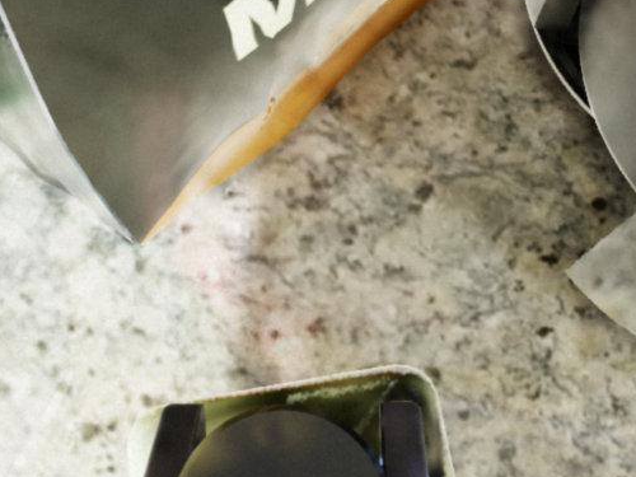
<question>does the camera sit more than 70 cm from pixel (x=342, y=272)</question>
<answer>No.</answer>
<question>What's the straight distance from pixel (x=560, y=387) over to pixel (x=342, y=272)? Roughly is fine.</question>
<answer>10 cm.</answer>
<question>Distance of pixel (x=569, y=454) from camera < 100 cm?</question>
<answer>Yes.</answer>
<question>Camera distance of pixel (x=574, y=468)? Roughly is fine.</question>
<answer>45 cm.</answer>
<question>Measure the straight-line distance from pixel (x=574, y=468) to pixel (x=107, y=470). Roughly is fine.</question>
<answer>19 cm.</answer>
<question>What's the range from the camera to pixel (x=107, y=470)? Roughly is fine.</question>
<answer>46 cm.</answer>
<question>From where this photo was taken, how far away is pixel (x=210, y=314)? Roughly is fine.</question>
<answer>47 cm.</answer>
<question>Camera-to-pixel (x=401, y=332) range? Roughly is fine.</question>
<answer>47 cm.</answer>
